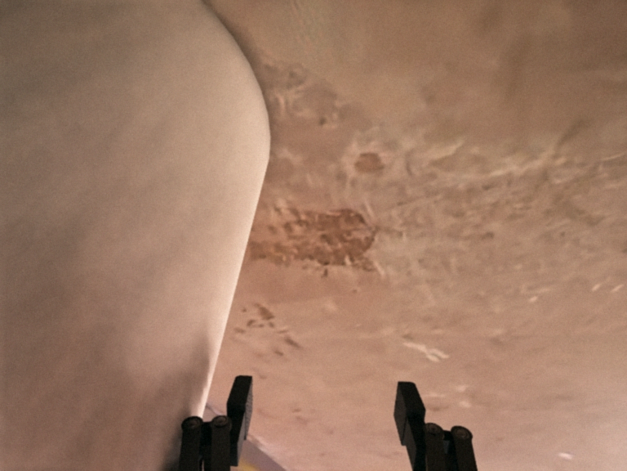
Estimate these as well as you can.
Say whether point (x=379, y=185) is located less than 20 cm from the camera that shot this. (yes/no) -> No
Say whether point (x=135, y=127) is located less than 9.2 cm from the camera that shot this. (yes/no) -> No
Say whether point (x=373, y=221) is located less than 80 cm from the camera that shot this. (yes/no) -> Yes
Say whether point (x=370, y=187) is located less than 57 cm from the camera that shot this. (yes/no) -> Yes
